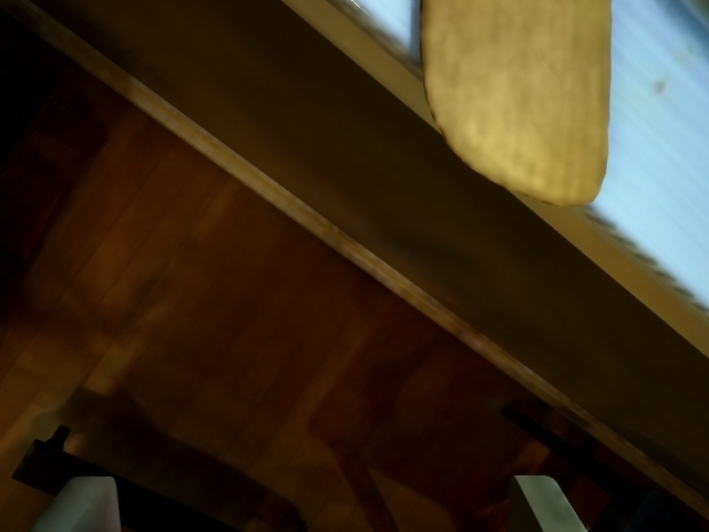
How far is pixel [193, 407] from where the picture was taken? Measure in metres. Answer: 1.143 metres
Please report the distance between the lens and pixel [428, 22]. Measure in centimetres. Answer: 16.7 centimetres
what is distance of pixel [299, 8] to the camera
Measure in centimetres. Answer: 23.1 centimetres
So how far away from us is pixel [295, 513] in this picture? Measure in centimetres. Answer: 122.2 centimetres
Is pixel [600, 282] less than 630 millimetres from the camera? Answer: yes
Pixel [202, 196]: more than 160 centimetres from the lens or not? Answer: no
